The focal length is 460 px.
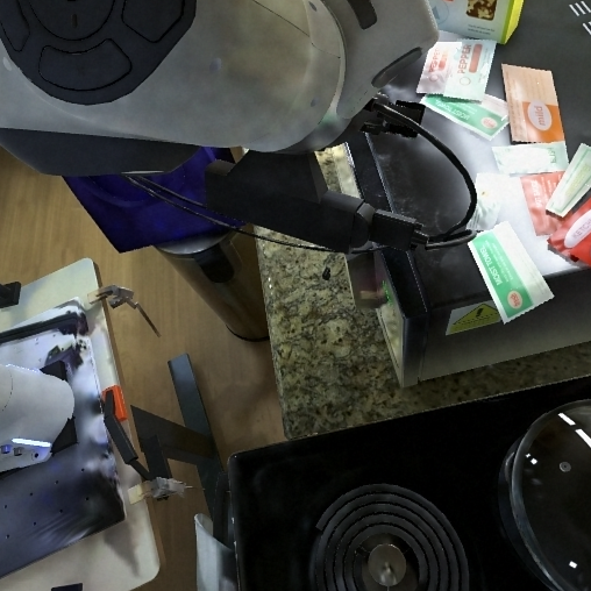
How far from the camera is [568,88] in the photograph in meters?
0.50

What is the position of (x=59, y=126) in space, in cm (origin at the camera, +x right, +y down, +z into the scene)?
(-10.5, -7.5, 20.3)

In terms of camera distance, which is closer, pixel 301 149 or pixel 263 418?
pixel 301 149

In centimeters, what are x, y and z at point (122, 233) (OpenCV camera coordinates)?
(-41.7, -15.1, 110.1)

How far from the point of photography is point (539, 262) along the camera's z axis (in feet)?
1.39

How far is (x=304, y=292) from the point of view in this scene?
78.4cm

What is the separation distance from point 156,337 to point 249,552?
52.67 inches

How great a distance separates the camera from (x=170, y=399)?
66.42 inches

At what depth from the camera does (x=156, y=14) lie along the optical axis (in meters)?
0.14

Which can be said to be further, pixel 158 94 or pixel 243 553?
pixel 243 553

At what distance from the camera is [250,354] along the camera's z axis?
169.9 cm

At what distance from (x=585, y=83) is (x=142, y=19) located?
538 mm

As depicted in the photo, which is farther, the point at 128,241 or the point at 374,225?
the point at 128,241

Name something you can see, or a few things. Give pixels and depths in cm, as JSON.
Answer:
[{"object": "packet", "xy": [582, 170], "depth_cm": 44.9}]

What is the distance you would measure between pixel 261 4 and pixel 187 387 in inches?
61.05

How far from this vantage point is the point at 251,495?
0.61m

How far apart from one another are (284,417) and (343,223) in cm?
46.8

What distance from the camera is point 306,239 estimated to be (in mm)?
323
